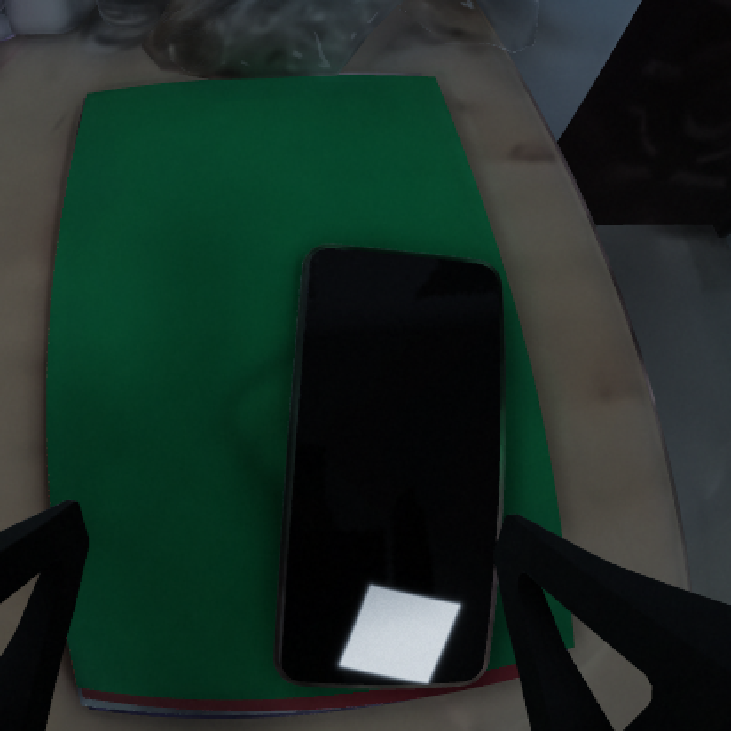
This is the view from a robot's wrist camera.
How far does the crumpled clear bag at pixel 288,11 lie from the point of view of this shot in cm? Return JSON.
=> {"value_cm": 20.9}
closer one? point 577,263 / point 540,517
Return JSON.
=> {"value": "point 540,517"}
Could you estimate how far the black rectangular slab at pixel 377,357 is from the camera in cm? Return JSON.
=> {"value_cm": 17.6}
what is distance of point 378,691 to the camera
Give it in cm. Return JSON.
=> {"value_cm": 15.9}
